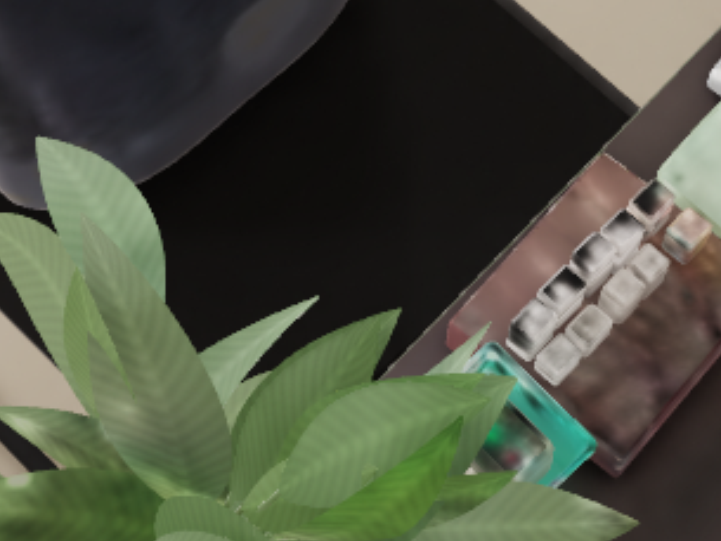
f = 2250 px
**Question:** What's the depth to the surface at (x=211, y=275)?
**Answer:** about 1.72 m

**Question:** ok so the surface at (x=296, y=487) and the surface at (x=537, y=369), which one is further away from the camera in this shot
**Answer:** the surface at (x=537, y=369)

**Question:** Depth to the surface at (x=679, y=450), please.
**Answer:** about 1.41 m

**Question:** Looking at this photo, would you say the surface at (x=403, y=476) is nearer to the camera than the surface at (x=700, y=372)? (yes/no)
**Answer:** yes

